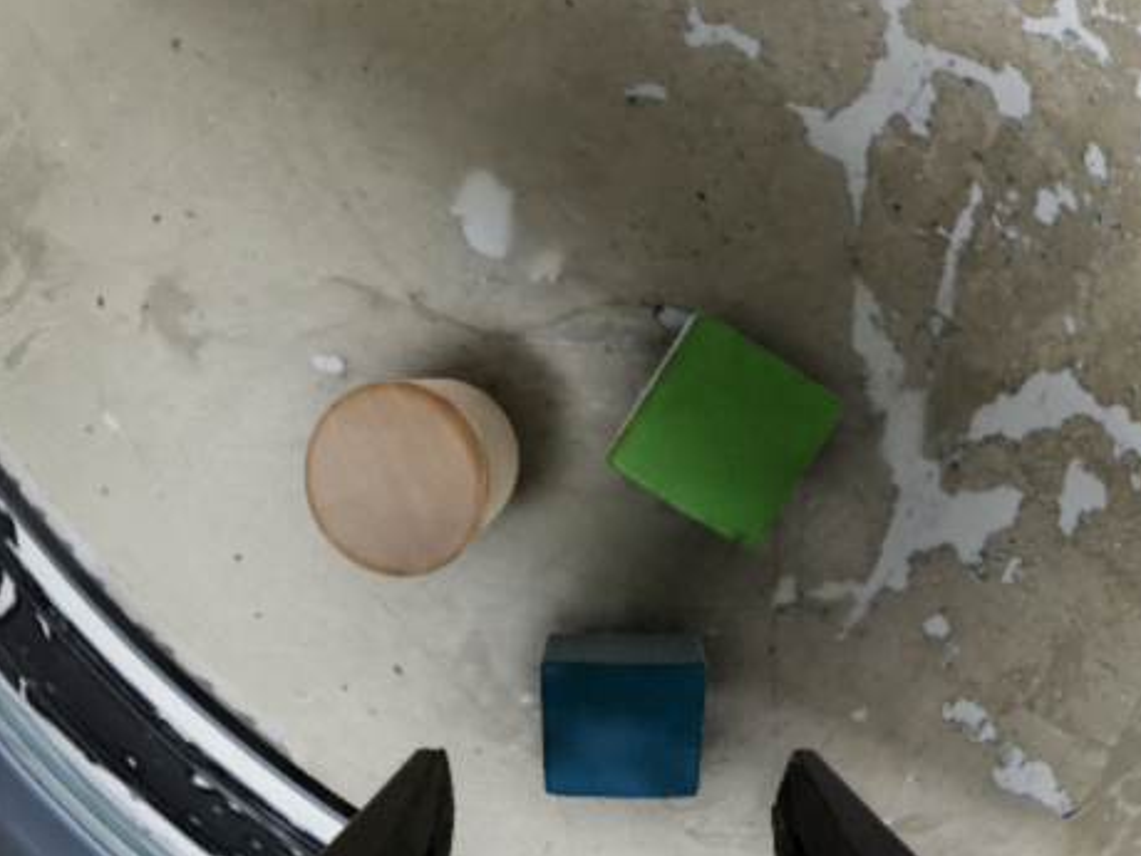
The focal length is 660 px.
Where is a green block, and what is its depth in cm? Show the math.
Position in the image: (718, 415)
Endpoints: (675, 508), (772, 355)
Size in the image = √((772 − 675)² + (508 − 355)²) = 181 px
True size ≈ 2.9 cm
Depth = focal length × true size / size in the image = 660 × 2.9 / 181 = 10.6 cm
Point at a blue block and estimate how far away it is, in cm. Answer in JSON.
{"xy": [591, 700], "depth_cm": 10.6}
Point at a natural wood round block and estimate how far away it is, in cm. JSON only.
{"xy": [425, 460], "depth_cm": 9.0}
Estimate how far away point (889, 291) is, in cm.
12.0
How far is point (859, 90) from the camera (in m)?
0.12
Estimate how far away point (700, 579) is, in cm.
12.1
